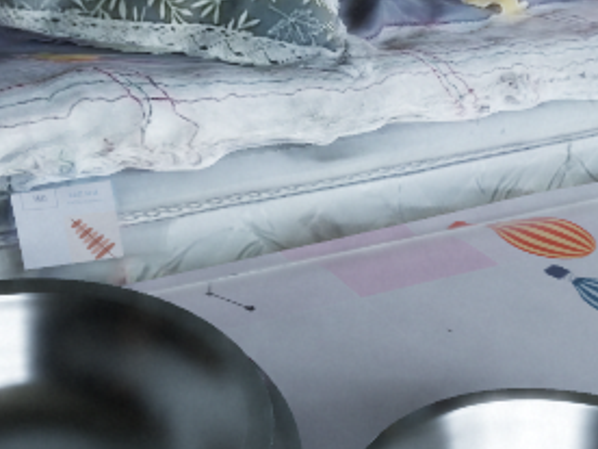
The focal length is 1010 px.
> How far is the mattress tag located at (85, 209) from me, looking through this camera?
53 cm
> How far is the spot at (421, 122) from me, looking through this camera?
68 cm
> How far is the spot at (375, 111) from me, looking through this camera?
64 cm
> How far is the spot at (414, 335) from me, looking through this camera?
49 cm
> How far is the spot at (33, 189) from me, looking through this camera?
52 cm
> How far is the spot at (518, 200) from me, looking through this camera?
68 cm
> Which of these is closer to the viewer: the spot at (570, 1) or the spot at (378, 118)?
the spot at (378, 118)
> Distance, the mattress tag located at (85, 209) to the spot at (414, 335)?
18 cm
